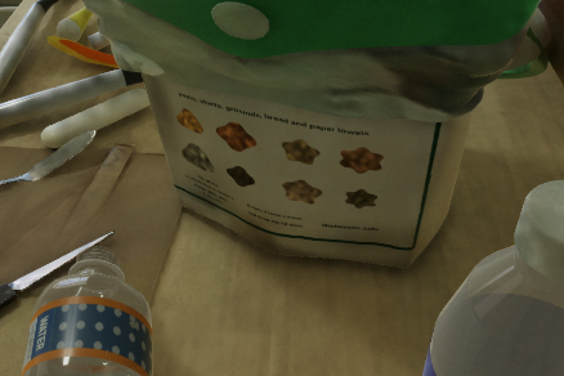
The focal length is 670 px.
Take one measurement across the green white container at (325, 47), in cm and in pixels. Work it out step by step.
Real span ≈ 26.5 cm
Opposite edges: (112, 50), (548, 50)
Span in pixels = 548 - 112 = 436 px
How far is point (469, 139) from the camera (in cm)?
57.5
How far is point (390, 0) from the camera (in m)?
0.31
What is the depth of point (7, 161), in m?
0.59
